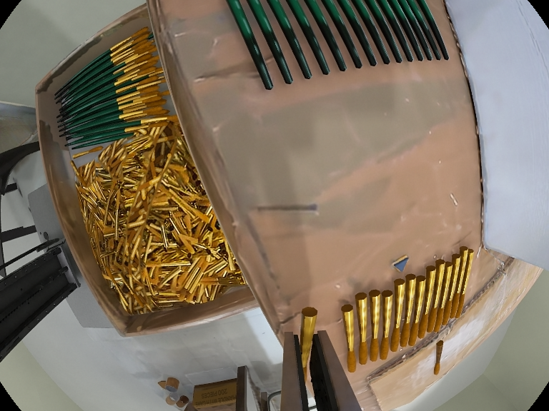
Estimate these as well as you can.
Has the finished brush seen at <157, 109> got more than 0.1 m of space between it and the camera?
yes

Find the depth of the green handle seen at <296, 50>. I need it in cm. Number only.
7.8

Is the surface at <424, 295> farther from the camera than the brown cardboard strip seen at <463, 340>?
no

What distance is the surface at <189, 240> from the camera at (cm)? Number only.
23.9

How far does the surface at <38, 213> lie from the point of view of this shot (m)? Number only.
0.462

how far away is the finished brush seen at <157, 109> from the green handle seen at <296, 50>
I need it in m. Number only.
0.230

